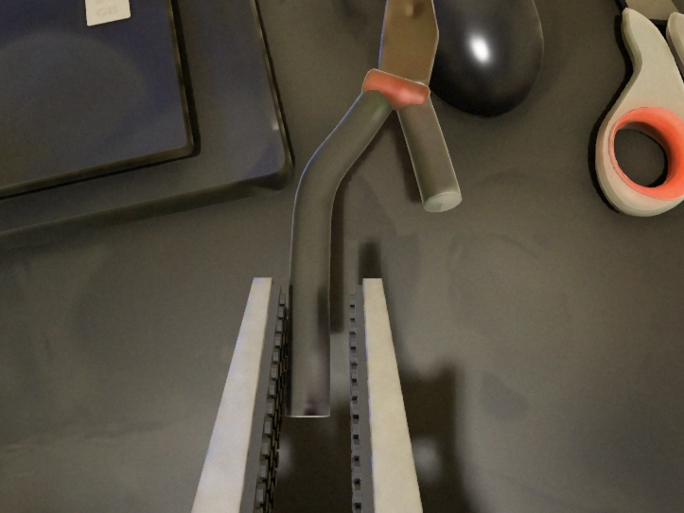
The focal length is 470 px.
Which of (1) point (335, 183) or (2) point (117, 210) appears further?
(2) point (117, 210)

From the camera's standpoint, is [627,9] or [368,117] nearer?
[368,117]

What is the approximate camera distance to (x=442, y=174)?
0.132m

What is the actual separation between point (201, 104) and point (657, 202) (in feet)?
0.628

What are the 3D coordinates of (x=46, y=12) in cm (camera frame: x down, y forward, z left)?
(-10.2, 19.7, 12.4)

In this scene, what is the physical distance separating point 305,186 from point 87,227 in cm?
12.1

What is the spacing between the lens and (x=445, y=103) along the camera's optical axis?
0.214 meters

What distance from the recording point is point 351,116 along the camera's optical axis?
0.457 ft

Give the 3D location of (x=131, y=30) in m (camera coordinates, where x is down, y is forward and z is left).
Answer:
(-0.093, 0.193, 0.087)

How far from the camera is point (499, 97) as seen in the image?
196 millimetres

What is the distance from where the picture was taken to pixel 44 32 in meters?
0.194

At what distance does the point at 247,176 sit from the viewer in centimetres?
19.2

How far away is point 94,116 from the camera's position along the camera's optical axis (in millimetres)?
184

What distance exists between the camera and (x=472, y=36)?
189 millimetres

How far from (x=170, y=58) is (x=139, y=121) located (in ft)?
0.098

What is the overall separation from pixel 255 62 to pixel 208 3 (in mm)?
39

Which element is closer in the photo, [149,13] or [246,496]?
[246,496]

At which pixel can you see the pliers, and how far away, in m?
[403, 90], 0.141 m
